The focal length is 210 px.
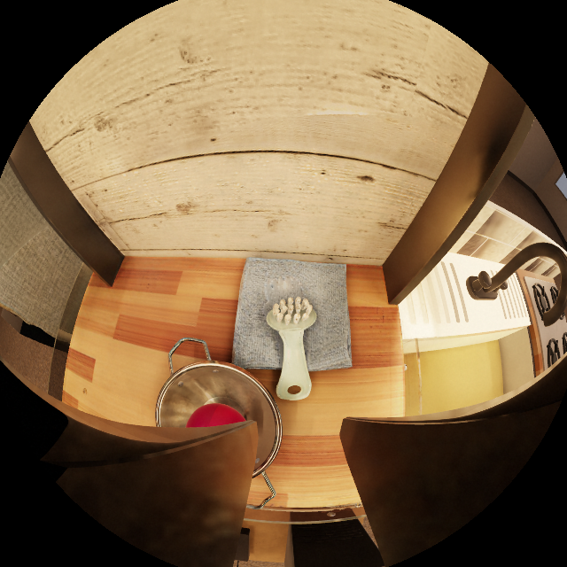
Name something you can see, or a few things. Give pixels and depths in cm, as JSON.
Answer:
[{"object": "brush", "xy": [293, 357], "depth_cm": 15.4}]

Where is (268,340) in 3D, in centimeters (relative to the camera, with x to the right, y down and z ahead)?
(-1.2, 4.7, 16.8)

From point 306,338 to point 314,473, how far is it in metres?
0.122

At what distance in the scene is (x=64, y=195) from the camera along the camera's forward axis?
0.105 m

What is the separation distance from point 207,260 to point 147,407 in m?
0.165

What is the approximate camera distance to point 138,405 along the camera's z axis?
14.1 centimetres

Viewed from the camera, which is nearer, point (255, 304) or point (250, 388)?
point (250, 388)

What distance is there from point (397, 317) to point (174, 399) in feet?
0.710

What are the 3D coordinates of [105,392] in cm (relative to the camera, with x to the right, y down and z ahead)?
(-18.7, 11.4, 14.1)

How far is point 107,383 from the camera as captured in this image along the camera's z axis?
0.146 meters

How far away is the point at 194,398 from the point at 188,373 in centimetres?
3.0

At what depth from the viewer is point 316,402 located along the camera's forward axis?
151mm

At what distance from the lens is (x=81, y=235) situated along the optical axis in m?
0.141

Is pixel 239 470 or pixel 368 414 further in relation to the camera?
pixel 368 414

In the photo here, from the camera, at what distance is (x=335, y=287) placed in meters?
0.190

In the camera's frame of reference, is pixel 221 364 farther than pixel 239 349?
No

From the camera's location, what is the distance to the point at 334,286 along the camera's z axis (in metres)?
0.190

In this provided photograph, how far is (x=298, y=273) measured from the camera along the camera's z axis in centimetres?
19.6
